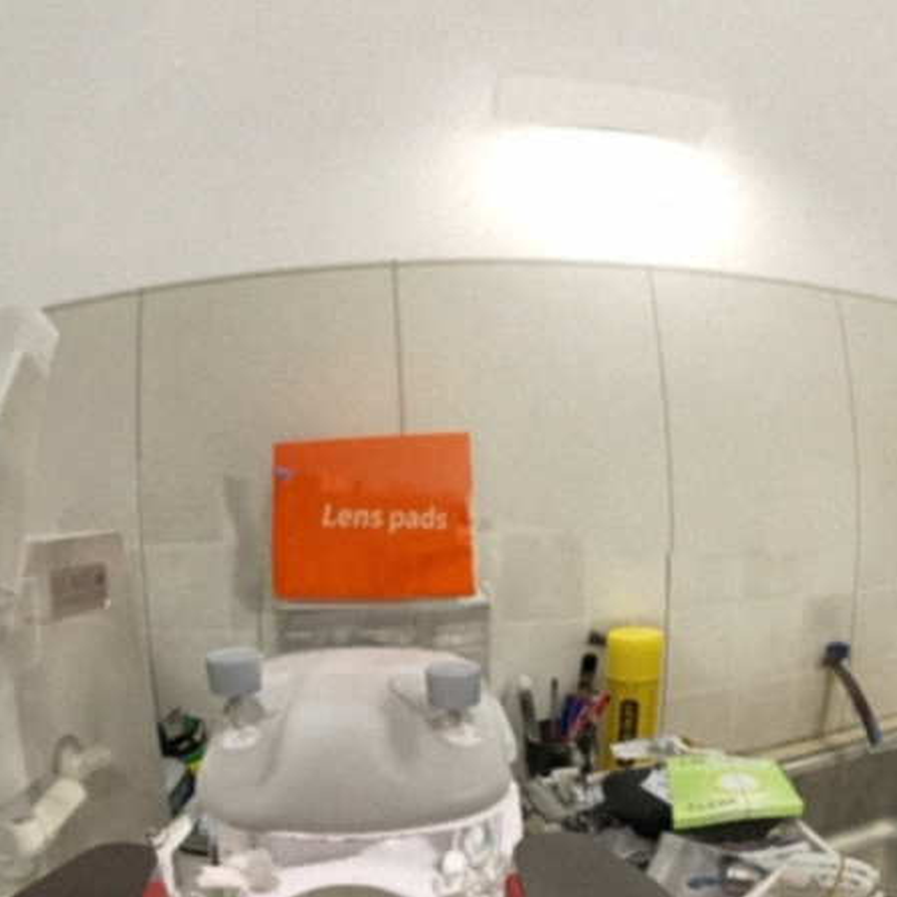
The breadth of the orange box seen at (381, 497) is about 191 mm.
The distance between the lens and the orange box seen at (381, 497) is 546 mm.
